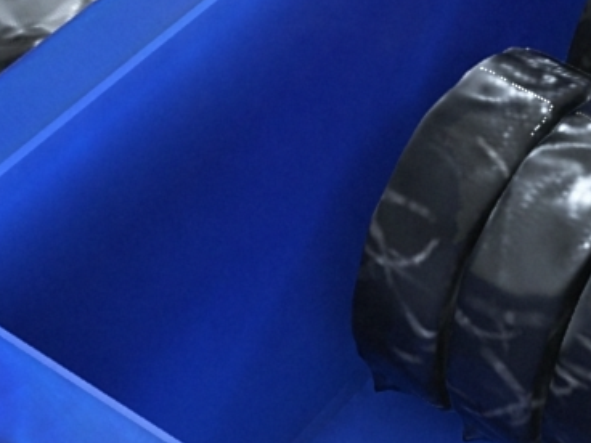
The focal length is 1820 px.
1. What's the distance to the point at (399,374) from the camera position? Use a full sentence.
The image puts the point at (399,374) at a depth of 36.1 cm.
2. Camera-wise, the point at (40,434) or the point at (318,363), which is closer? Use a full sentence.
Weighing the point at (40,434) against the point at (318,363) for camera distance, the nearer is the point at (40,434).
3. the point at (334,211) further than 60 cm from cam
Nope.
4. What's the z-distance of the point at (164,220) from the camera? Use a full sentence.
The z-distance from the camera to the point at (164,220) is 31.2 cm.
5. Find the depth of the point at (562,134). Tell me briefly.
The depth of the point at (562,134) is 34.0 cm.
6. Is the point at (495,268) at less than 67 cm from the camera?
Yep.
